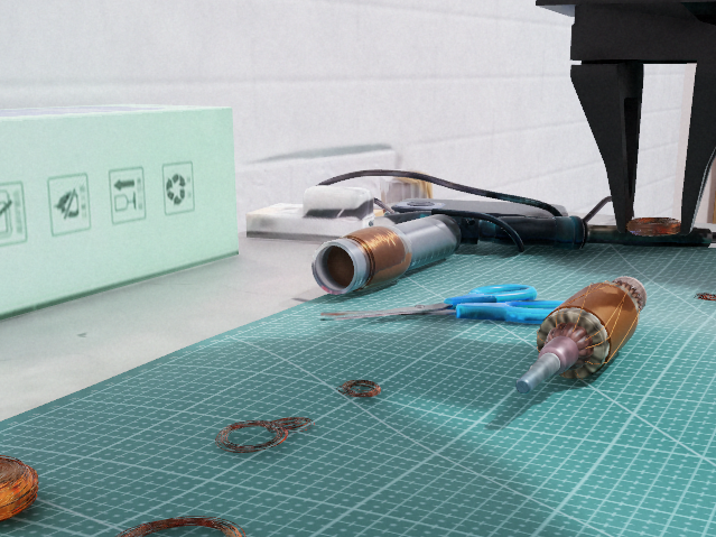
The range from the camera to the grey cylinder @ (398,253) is 57.6cm.
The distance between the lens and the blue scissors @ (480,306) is 48.7cm.
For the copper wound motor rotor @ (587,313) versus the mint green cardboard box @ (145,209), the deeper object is the mint green cardboard box.
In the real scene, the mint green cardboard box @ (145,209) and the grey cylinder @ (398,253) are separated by 17.0cm, point to point.
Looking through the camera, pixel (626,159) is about 40.6cm away.
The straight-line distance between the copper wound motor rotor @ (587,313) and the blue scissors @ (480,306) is 10.6cm.
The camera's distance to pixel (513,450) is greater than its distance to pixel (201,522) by 7.6cm.
